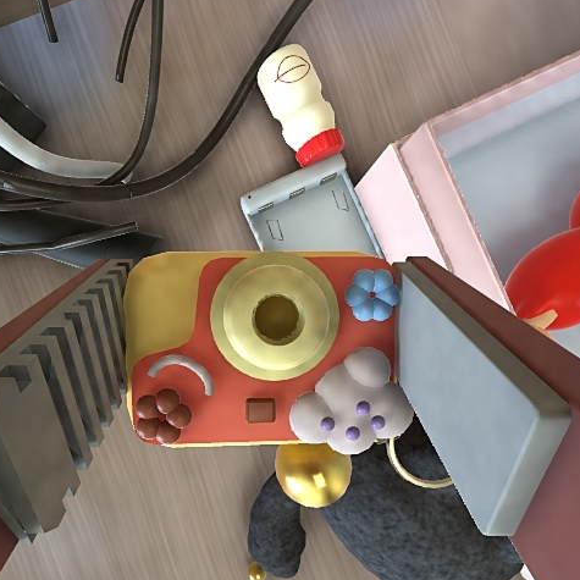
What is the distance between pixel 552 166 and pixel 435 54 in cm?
7.4

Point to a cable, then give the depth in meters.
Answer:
(214, 136), 0.169 meters

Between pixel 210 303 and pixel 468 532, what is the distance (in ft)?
0.345

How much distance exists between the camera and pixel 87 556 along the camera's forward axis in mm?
154

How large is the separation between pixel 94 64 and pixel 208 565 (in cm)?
24.0

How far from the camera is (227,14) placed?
0.581 ft

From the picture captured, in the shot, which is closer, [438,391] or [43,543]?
[438,391]

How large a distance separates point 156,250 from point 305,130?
7.9 cm

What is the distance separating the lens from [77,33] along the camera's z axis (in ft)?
0.556

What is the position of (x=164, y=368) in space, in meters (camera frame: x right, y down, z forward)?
(-0.022, 0.014, 0.060)

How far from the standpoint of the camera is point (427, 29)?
0.610ft

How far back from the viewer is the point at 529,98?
13.6 centimetres

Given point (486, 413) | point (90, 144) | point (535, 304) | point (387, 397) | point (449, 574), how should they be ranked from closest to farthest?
point (486, 413), point (387, 397), point (449, 574), point (535, 304), point (90, 144)

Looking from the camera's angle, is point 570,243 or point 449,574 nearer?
point 449,574

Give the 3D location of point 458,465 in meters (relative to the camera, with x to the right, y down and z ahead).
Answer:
(0.020, 0.022, 0.045)

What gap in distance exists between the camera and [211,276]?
2.42 inches

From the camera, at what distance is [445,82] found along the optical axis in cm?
18.5

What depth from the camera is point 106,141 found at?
0.550 feet
